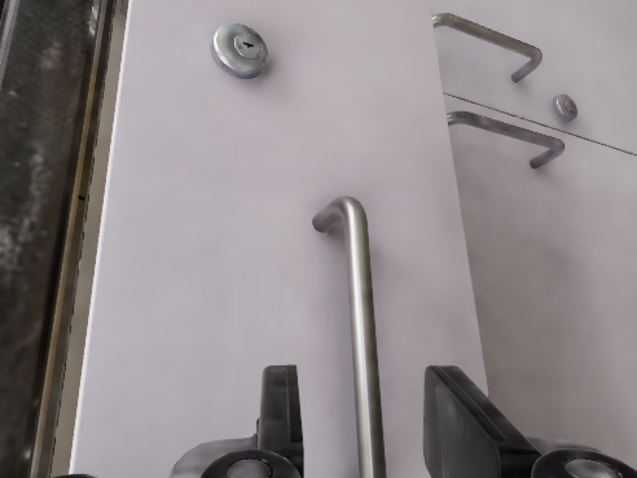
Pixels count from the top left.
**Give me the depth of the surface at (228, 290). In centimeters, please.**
roughly 16.8 cm

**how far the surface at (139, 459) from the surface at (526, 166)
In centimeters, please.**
roughly 33.9 cm

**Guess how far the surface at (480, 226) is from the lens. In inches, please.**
roughly 13.2 in

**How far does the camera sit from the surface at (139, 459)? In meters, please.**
roughly 0.138 m

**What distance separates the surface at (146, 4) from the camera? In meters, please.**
roughly 0.192 m

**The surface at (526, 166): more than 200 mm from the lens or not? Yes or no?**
yes

